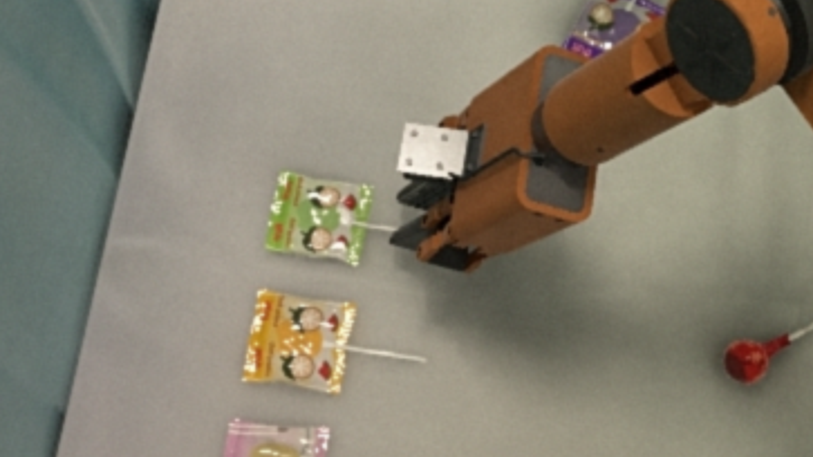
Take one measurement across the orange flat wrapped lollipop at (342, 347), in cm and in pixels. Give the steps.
Real size: about 10.9 cm
Opposite edges: (250, 334), (425, 360)
Apparent size = sqrt((425 - 250)^2 + (360 - 334)^2) = 177 px
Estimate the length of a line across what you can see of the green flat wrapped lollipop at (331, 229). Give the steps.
Real size: about 5.0 cm
Opposite edges: (326, 257), (340, 181)
Apparent size = sqrt((340 - 326)^2 + (257 - 181)^2) = 77 px
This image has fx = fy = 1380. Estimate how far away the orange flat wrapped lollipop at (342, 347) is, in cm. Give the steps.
Distance from the camera = focal length * real size / apparent size = 1380 * 10.9 / 177 = 85.0 cm
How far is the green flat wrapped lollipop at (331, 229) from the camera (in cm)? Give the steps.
Distance from the camera = focal length * real size / apparent size = 1380 * 5.0 / 77 = 89.6 cm
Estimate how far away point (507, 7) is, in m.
0.915
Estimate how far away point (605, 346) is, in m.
0.843
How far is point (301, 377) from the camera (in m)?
0.835
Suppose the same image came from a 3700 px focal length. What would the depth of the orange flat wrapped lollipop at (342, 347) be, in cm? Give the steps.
Distance from the camera = focal length * real size / apparent size = 3700 * 10.9 / 177 = 227.9 cm
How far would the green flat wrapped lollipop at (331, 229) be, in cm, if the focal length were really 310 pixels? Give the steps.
Distance from the camera = focal length * real size / apparent size = 310 * 5.0 / 77 = 20.1 cm
